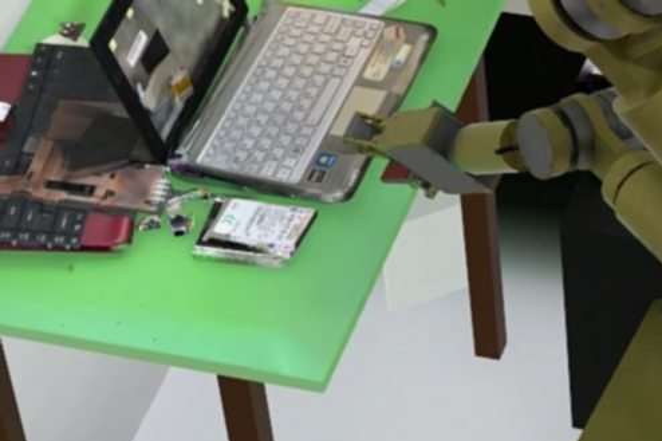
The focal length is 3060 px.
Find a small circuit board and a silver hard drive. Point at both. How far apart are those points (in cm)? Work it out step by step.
Small circuit board: at (173, 209), depth ≈ 314.3 cm
Silver hard drive: at (261, 243), depth ≈ 309.4 cm
Offset in the image plane ≈ 10.2 cm
Depth offset = 314.3 − 309.4 = 4.9 cm
Distance = √(offset in the image plane² + depth offset²) = √(10.2² + 4.9²) = 11.3 cm
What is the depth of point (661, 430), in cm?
352.8
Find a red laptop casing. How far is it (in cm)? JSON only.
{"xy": [103, 224], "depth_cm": 311.5}
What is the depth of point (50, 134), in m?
3.19
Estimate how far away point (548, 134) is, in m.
2.74
